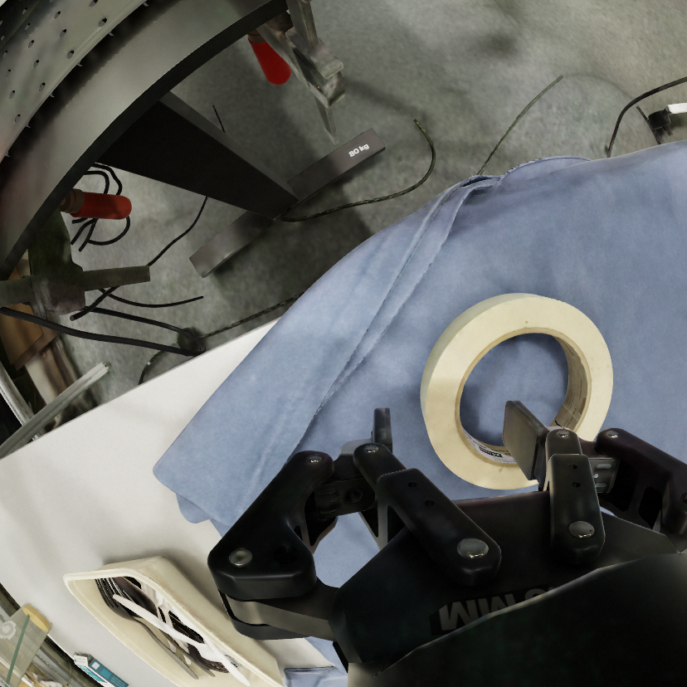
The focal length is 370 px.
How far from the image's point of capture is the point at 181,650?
26.3cm

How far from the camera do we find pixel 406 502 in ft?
0.270

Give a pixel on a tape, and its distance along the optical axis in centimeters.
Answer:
(454, 444), 18.6 centimeters

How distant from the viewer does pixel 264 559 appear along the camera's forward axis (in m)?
0.070

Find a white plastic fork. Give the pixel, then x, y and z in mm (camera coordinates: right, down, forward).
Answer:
(147, 615), at (-190, 258, 251)

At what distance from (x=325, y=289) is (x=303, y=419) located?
7.3cm

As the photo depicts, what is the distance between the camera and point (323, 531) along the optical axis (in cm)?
10.9

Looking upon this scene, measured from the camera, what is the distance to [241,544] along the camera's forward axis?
74 mm

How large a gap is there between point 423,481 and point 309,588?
40mm

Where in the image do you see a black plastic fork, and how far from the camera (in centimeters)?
(118,610), 24.9 centimeters

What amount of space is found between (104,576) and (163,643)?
0.139 m

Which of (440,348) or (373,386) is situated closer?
(440,348)

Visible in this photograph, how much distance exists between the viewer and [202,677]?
0.285 metres

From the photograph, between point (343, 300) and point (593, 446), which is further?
point (343, 300)

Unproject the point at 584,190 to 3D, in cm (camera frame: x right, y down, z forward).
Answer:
(13.9, -8.8, 16.9)

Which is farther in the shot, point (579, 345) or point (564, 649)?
point (579, 345)

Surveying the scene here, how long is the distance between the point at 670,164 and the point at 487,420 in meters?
0.216

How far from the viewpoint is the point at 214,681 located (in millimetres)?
282

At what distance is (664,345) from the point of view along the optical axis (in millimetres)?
186

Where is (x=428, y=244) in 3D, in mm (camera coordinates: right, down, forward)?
(45, -52, 187)
